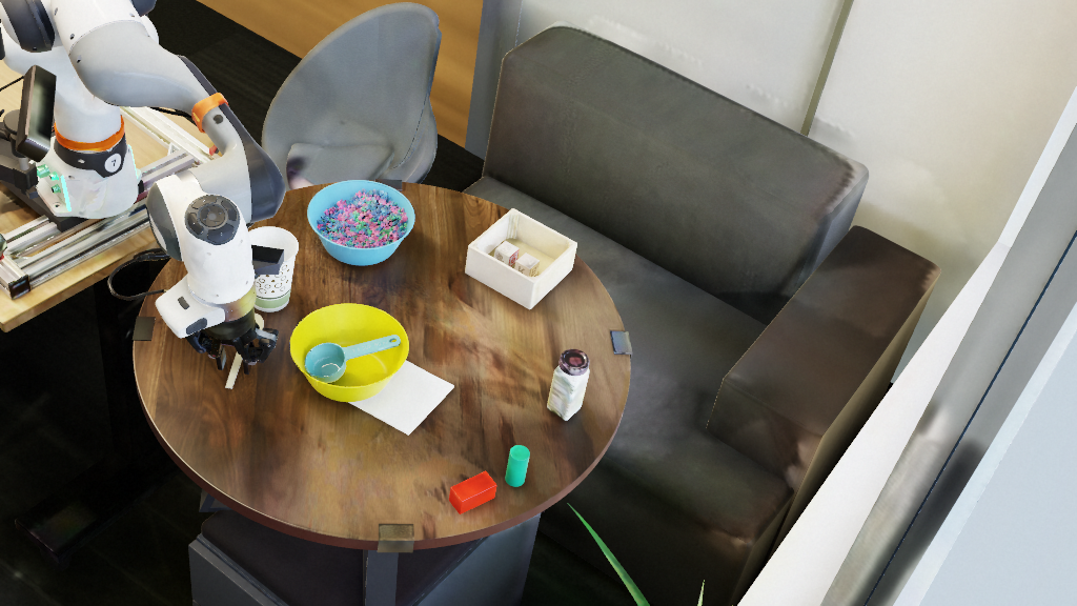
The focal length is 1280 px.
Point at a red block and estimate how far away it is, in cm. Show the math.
Position in the image: (470, 496)
Opposite edges: (451, 502), (494, 481)
Size in pixels = √((494 - 451)² + (502 - 481)²) = 48 px
True size ≈ 6.7 cm
Depth = focal length × true size / size in pixels = 1280 × 6.7 / 48 = 178.7 cm
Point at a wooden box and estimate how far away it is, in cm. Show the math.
Position in the image: (534, 240)
Opposite edges: (480, 235), (561, 280)
Size in pixels = √((561 - 480)² + (280 - 235)²) = 93 px
True size ≈ 15.4 cm
Depth = focal length × true size / size in pixels = 1280 × 15.4 / 93 = 212.0 cm
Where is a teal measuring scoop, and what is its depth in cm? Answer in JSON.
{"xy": [330, 363], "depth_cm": 193.1}
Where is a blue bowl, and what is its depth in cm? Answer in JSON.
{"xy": [343, 189], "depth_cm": 215.7}
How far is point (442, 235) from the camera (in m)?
2.191
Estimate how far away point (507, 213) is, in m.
2.162
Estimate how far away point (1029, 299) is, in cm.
134.6
